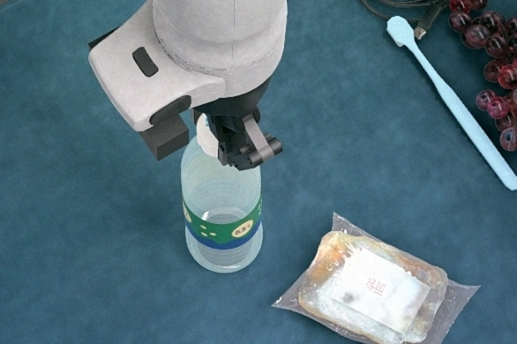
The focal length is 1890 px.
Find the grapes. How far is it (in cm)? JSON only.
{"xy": [493, 26], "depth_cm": 166.7}
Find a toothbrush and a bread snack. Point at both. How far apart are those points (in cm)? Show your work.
Toothbrush: pixel (407, 38), depth ~ 168.7 cm
Bread snack: pixel (404, 294), depth ~ 155.9 cm
Difference in the image plane ~ 21.8 cm
Depth difference = 168.7 - 155.9 = 12.8 cm
Total distance = sqrt(difference in the image plane**2 + depth difference**2) = sqrt(21.8**2 + 12.8**2) = 25.3 cm
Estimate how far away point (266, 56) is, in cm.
123.5
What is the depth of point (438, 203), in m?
1.642
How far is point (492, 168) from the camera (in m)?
1.654
